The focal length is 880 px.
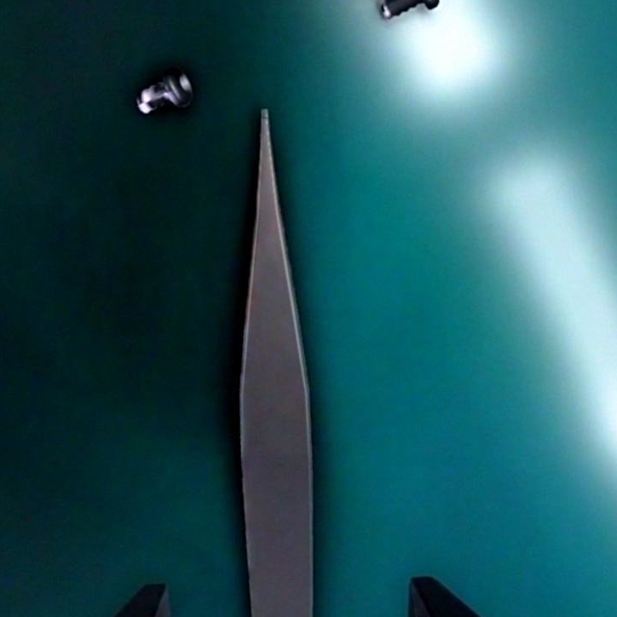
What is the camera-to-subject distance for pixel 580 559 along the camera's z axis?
0.14 meters

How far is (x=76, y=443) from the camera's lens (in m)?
0.13

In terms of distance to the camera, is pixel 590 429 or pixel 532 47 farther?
pixel 590 429

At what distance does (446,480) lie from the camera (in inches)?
5.43

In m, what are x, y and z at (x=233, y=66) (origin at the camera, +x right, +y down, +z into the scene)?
(-0.010, -0.031, 0.114)

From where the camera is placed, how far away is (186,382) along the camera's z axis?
130 millimetres

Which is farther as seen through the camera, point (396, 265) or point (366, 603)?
point (366, 603)

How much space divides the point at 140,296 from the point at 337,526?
48 millimetres

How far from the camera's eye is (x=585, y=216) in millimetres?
124

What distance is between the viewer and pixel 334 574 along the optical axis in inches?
5.64

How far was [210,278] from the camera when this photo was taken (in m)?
0.12

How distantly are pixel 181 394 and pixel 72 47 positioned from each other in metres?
0.05

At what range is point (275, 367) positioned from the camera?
4.73 inches

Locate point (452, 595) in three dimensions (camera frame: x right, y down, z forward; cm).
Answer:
(1.6, 3.3, 10.2)

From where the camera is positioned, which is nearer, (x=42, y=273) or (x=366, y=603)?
(x=42, y=273)

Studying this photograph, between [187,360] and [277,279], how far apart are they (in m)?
0.02

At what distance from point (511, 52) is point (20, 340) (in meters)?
0.08
